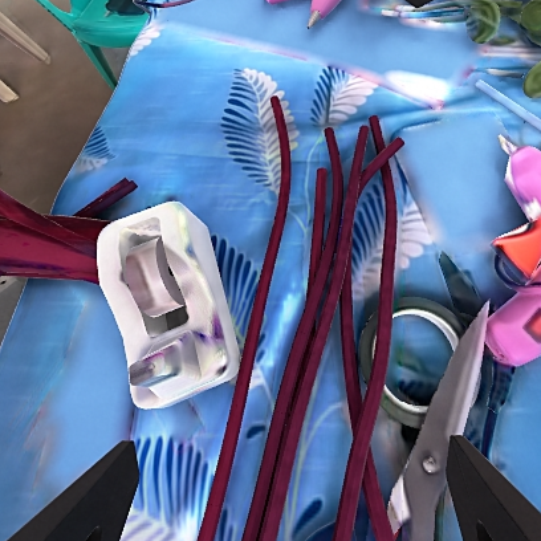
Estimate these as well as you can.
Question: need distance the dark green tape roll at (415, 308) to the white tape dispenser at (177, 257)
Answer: 134 mm

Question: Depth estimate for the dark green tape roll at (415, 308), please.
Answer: 178 mm

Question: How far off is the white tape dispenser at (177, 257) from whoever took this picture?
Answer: 182 mm

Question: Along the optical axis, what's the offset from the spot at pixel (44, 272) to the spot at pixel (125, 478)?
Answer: -127 mm

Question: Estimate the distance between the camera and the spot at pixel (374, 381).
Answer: 167 mm

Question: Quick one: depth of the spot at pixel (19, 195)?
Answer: 1206 mm

